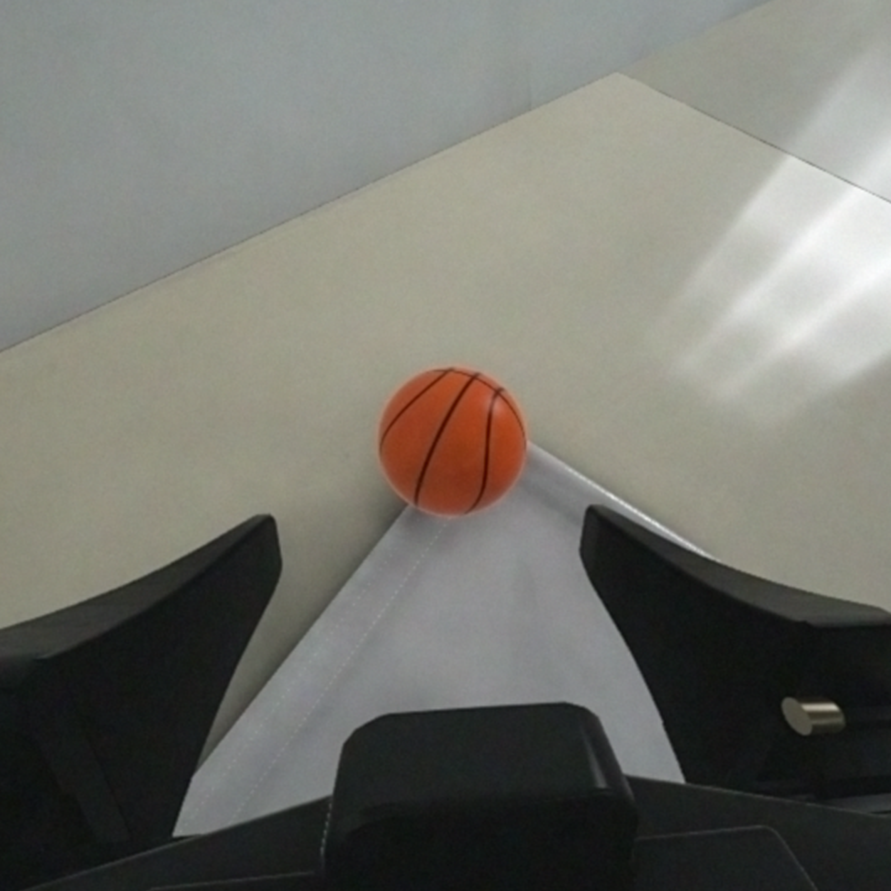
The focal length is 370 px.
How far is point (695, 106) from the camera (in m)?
0.407
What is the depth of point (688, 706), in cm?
7.9
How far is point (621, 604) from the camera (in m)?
0.105
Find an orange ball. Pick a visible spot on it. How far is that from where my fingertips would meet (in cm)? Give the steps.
Where the fingertips would meet: at (437, 539), depth ≈ 12.3 cm
Orange ball: at (478, 453), depth ≈ 12.4 cm
Forward = object depth - fingertip depth = 12.4 - 12.3 = 0.1 cm
Right of the fingertips ≈ 1.3 cm
Down from the fingertips ≈ -2.7 cm
Straight-line distance = sqrt(forward^2 + right^2 + down^2) = sqrt(0.1^2 + 1.3^2 + (-2.7)^2) = 3.0 cm
